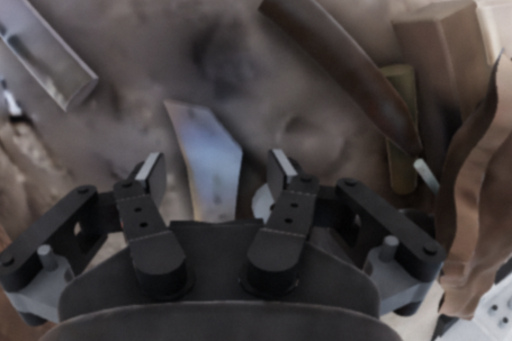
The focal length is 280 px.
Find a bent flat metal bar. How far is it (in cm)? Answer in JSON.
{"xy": [215, 150], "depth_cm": 15.9}
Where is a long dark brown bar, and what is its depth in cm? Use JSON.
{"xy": [297, 7], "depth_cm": 11.9}
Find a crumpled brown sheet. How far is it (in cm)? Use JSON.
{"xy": [484, 203], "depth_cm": 10.8}
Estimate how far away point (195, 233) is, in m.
0.082
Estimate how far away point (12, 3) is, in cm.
11.2
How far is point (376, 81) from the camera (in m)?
0.123
